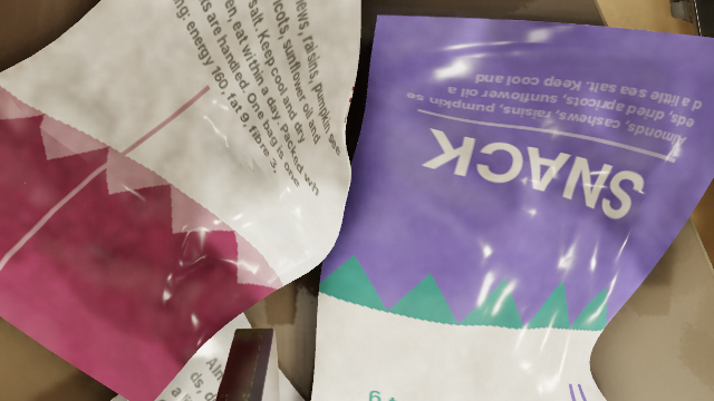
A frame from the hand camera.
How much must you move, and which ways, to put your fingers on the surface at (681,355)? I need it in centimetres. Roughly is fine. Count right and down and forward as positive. [4, 1, 1]
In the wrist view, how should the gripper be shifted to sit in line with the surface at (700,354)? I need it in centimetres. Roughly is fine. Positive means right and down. [5, 1]
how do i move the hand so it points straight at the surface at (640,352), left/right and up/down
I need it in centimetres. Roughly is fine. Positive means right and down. [3, 1]
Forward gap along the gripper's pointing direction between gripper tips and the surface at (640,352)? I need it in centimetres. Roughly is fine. 1
